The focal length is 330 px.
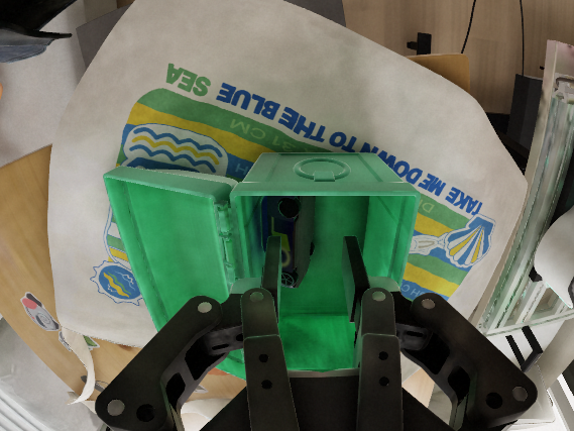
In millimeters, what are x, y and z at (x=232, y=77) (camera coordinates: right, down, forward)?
(-28, -70, 155)

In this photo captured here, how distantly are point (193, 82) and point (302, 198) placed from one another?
8.2cm

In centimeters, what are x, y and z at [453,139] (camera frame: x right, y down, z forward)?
(9.6, -4.3, 16.9)

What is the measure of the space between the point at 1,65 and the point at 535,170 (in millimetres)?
1218

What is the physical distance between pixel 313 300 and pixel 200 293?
8.2 centimetres

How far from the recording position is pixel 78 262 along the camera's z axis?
21.6cm

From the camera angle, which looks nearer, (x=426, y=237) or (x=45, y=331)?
(x=426, y=237)

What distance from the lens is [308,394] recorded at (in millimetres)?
85

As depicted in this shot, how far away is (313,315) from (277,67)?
17.4 centimetres

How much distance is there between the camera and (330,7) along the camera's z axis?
562 mm

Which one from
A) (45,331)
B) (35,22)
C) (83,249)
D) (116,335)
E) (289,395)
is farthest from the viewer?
(35,22)

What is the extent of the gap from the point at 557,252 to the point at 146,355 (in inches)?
20.98

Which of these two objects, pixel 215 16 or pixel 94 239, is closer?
pixel 215 16

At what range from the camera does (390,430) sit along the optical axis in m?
0.067

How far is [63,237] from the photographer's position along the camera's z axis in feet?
0.672

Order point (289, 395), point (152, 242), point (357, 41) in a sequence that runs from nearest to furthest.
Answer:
point (289, 395) → point (357, 41) → point (152, 242)

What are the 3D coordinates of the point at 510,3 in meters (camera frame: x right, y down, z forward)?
(0.827, -0.778, 0.831)

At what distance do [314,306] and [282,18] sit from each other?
0.190 meters

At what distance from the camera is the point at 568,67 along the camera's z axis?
0.315 metres

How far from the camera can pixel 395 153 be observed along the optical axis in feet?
0.581

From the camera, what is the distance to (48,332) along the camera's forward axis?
0.961 feet

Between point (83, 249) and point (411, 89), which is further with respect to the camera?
point (83, 249)

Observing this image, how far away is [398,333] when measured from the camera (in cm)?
11.3
